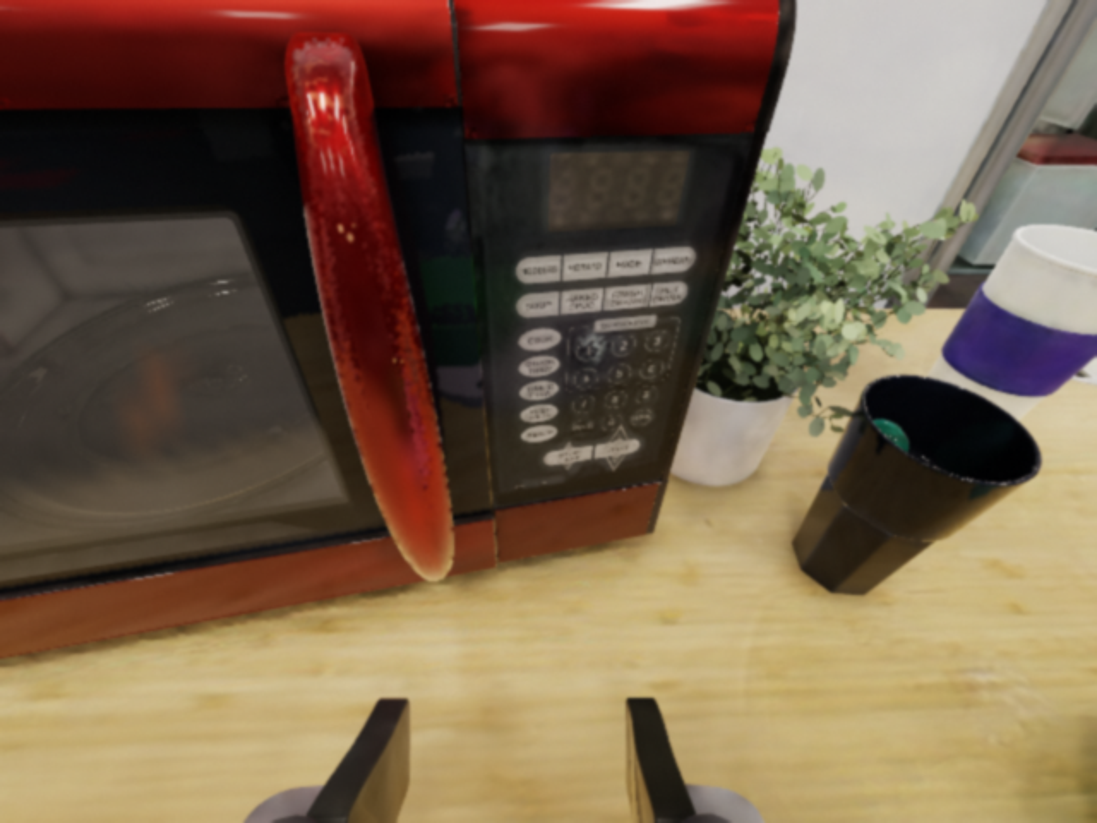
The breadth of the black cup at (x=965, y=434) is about 7.6 centimeters.
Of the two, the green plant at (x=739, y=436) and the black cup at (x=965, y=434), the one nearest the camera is the black cup.
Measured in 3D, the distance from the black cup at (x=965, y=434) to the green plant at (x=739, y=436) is 11.8 centimeters.
